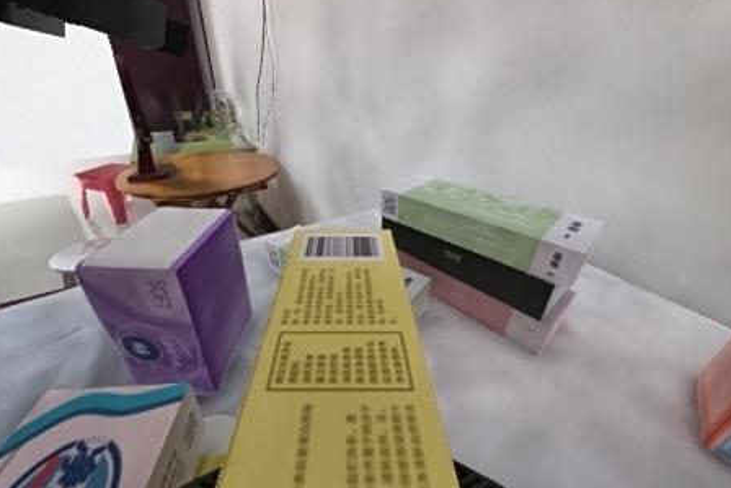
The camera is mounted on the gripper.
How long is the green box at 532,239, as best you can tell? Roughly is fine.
~0.19 m
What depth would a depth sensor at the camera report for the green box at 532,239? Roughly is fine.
~0.24 m
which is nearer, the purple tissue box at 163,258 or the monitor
the purple tissue box
